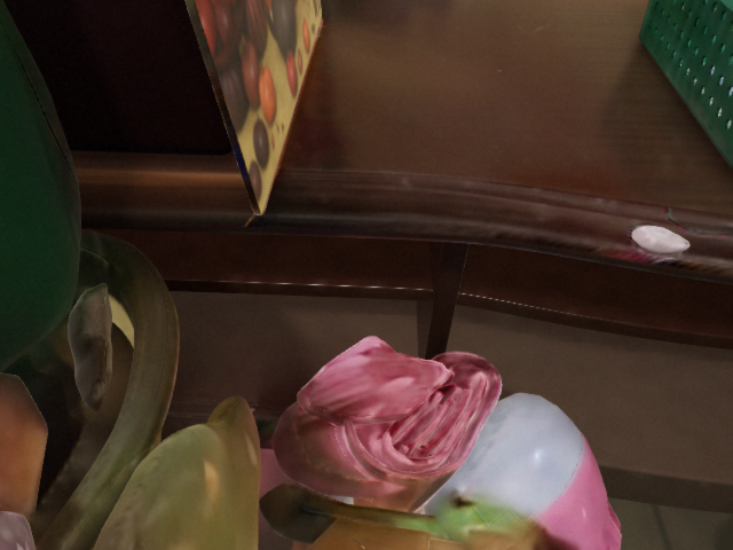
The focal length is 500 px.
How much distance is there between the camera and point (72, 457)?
241mm

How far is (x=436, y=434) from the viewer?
1.131ft

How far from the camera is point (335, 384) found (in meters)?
0.365

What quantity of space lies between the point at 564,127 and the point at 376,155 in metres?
0.139

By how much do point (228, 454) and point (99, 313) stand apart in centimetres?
10.1

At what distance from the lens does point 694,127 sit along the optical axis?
35.7 centimetres

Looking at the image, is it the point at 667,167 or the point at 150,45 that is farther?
the point at 667,167

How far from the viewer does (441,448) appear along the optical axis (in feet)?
1.148

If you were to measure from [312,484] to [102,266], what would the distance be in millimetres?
205

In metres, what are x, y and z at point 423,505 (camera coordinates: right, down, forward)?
(0.041, 0.168, 0.363)

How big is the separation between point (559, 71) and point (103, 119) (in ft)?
1.138

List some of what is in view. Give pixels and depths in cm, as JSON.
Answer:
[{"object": "picture board", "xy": [252, 71], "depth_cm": 26.8}]

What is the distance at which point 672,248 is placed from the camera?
0.281 metres

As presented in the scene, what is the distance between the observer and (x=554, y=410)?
36.1 cm

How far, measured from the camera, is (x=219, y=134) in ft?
1.000

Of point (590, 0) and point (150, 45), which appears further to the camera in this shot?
point (590, 0)

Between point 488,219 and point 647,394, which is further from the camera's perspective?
point 647,394

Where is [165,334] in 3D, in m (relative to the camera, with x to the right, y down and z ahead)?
(-0.100, 0.029, 0.249)
